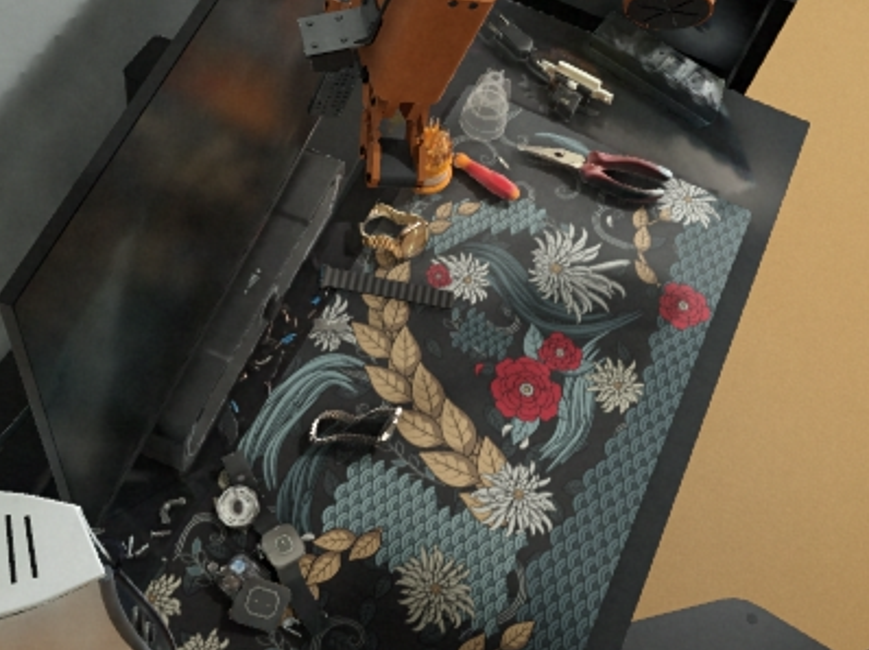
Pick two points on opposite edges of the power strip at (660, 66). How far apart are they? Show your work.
Actual span ≈ 16.8 cm
Edges: (598, 27), (720, 104)
Span in the image = √((720 - 598)² + (104 - 27)²) = 144 px
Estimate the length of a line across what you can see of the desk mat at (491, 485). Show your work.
Actual span ≈ 34.7 cm
Edges: (275, 388), (624, 546)
Span in the image = √((624 - 275)² + (546 - 388)²) = 383 px
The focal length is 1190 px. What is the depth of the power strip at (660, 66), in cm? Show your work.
Distance = focal length · actual span / span in the image = 1190 · 16.8 / 144 = 138.8 cm
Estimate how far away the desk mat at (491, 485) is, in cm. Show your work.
Distance = focal length · actual span / span in the image = 1190 · 34.7 / 383 = 107.8 cm
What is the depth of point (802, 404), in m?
2.057
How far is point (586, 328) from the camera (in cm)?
119.1
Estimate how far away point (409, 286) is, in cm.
117.5
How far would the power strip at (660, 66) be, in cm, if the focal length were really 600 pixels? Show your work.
Distance = focal length · actual span / span in the image = 600 · 16.8 / 144 = 70.0 cm
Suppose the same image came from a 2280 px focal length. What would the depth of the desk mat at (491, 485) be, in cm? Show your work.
Distance = focal length · actual span / span in the image = 2280 · 34.7 / 383 = 206.6 cm
